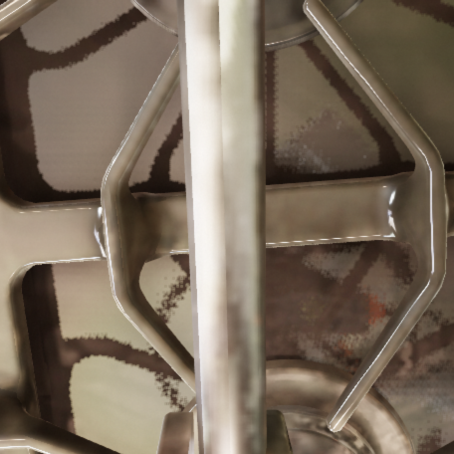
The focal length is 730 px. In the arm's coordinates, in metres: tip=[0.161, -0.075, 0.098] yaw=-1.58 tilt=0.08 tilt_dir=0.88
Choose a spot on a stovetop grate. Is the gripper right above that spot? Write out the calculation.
Stovetop grate: at (408, 200)
Where the gripper would land: (250, 306)
Offset right in the image: about 0.053 m
Offset up in the image: about 0.046 m
Image right, in the arm's axes = (cos(yaw), sin(yaw)) = (cos(-1.58), sin(-1.58)) = (-0.009, -1.000)
Image up, in the arm's axes = (-sin(yaw), cos(yaw)) = (1.000, -0.009)
Move = offset right * image right + offset up * image up = 0.053 * (-0.009, -1.000) + 0.046 * (1.000, -0.009) = (0.046, -0.053) m
Target = tip + move = (0.161, -0.075) + (0.046, -0.053) = (0.207, -0.128) m
Distance to move = sqrt(0.046^2 + (-0.053)^2) = 0.070 m
Lined up (within 0.02 m)? 0.070 >= 0.02, so no
